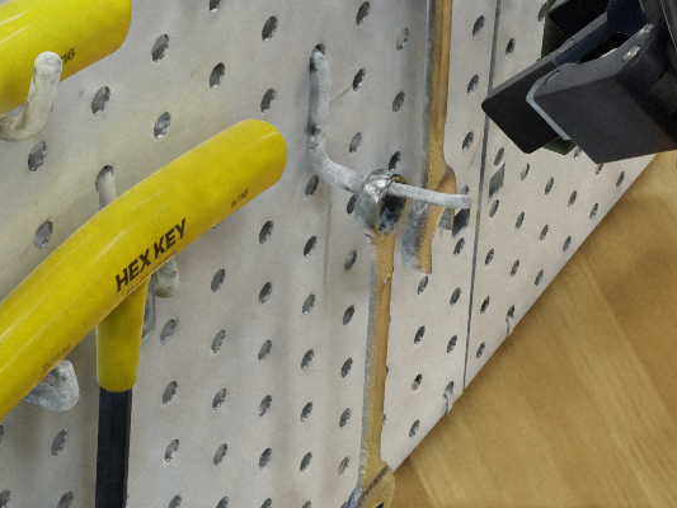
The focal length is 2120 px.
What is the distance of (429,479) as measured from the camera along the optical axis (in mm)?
820

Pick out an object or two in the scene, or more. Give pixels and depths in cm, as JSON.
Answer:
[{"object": "small wrench", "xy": [380, 208], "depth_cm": 64.6}, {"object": "large wrench", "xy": [435, 99], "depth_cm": 66.7}]

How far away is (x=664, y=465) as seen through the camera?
83.0 cm

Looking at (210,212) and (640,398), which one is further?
(640,398)

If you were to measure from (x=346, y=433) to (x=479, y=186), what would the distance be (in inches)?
4.09

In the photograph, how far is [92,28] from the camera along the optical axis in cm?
42.4

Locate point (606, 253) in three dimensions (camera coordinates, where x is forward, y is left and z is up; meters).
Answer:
(0.917, -0.116, 0.000)

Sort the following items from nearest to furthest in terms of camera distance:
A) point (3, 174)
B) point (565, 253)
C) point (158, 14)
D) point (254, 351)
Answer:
point (3, 174)
point (158, 14)
point (254, 351)
point (565, 253)

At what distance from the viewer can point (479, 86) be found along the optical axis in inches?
29.00

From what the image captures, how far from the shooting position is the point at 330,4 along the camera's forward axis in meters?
0.61

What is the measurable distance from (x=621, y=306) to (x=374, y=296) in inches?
10.30

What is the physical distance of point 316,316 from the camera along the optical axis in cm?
69.5

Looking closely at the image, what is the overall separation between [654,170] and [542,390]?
151 millimetres

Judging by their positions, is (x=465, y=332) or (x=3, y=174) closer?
(x=3, y=174)

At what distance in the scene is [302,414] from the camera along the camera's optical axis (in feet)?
2.69

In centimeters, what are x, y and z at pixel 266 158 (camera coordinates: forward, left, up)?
(55.8, 1.9, 2.5)

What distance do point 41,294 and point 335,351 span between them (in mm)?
237

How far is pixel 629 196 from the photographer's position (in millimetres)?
945
